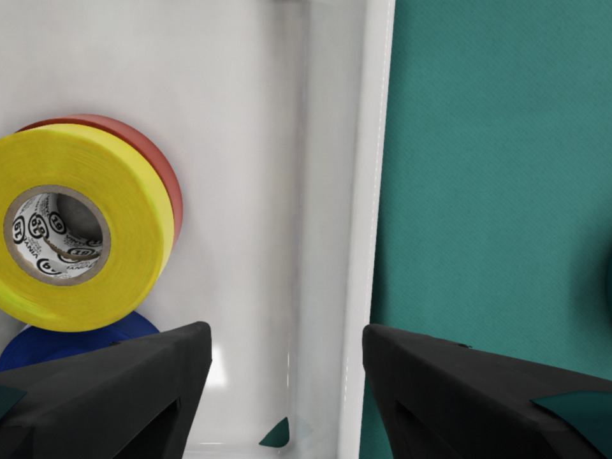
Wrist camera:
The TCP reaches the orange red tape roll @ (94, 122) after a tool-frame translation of seventy millimetres to the left, forty-five millimetres up and eighty-four millimetres forward.
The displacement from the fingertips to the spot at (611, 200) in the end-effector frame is one hundred twenty-nine millimetres to the right, fourteen millimetres up and ninety-one millimetres forward.
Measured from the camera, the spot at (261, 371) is two hundred forty-three millimetres away.
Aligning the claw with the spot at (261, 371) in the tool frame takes eleven millimetres to the left and seventy-two millimetres down.
